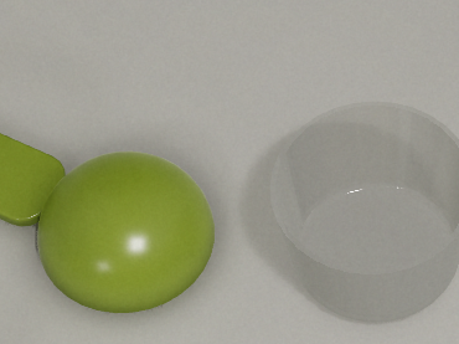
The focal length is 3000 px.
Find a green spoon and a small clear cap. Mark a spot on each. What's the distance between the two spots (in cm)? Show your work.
Green spoon: at (161, 221), depth ≈ 55.9 cm
Small clear cap: at (360, 222), depth ≈ 56.6 cm
Gap in the image plane ≈ 3.8 cm
Depth gap = 56.6 - 55.9 = 0.7 cm
Distance = √(gap in the image plane² + depth gap²) = √(3.8² + 0.7²) = 3.9 cm
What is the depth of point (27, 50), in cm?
59.9
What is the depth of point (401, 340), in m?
0.554
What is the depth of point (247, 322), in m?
0.560
